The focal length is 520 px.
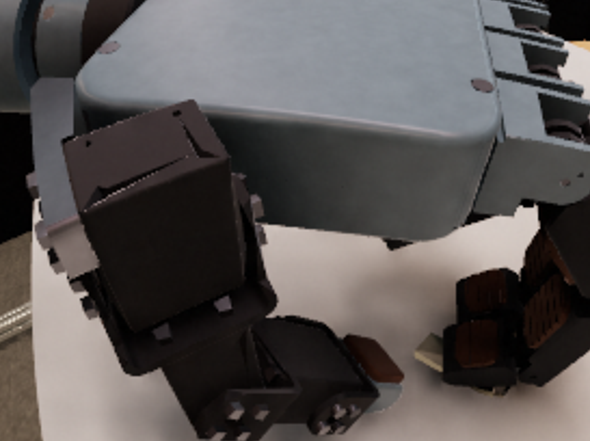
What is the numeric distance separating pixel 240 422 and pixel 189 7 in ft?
0.321

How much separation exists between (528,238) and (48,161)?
21.7cm

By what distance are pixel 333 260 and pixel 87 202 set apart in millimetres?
178

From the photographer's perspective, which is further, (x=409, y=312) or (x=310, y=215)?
(x=409, y=312)

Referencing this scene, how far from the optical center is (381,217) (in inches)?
4.15

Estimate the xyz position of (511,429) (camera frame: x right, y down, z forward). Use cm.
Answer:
(7.1, 7.2, 15.6)

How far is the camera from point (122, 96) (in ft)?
0.318

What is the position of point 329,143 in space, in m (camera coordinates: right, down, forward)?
(0.006, -0.014, 0.094)

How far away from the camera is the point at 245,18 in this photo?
118mm

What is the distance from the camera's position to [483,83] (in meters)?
0.102

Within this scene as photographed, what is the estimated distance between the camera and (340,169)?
9.8 cm

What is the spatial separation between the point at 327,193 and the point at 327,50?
0.102 feet

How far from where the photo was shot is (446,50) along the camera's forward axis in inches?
4.34

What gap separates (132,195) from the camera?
2.77 inches

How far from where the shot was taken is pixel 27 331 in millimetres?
1131

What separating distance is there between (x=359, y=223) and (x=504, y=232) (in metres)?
0.158

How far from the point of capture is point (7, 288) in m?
1.270

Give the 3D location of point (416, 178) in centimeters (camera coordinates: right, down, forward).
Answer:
(2.3, -0.8, 9.6)

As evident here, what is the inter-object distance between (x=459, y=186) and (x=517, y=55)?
44 millimetres
